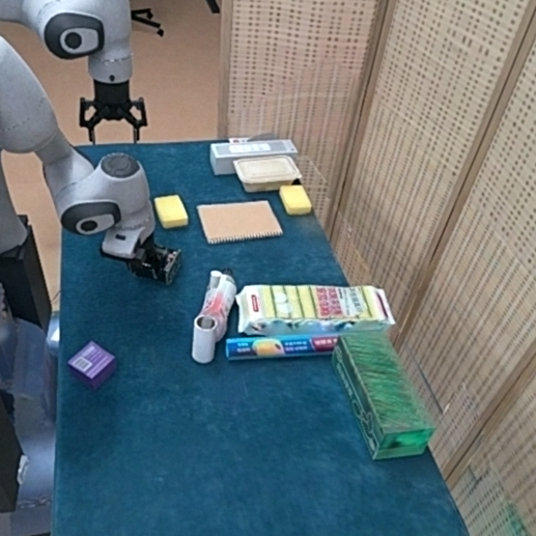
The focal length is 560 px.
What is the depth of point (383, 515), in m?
1.000
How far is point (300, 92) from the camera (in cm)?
180.8
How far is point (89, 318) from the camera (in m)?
1.284
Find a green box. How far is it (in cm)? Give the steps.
Position in the image: (386, 414)
Opposite edges: (356, 330), (409, 455)
Size in pixels = sqrt((409 - 356)^2 + (455 - 330)^2) = 136 px
Real size: about 26.4 cm
Distance = focal length * real size / size in pixels = 560 * 26.4 / 136 = 108.7 cm
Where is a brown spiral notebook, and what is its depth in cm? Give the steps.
Position in the image: (226, 228)
Opposite edges: (202, 225), (274, 216)
Size in pixels = sqrt((274 - 202)^2 + (225 - 216)^2) = 73 px
Real size: about 21.0 cm
Distance = focal length * real size / size in pixels = 560 * 21.0 / 73 = 161.1 cm
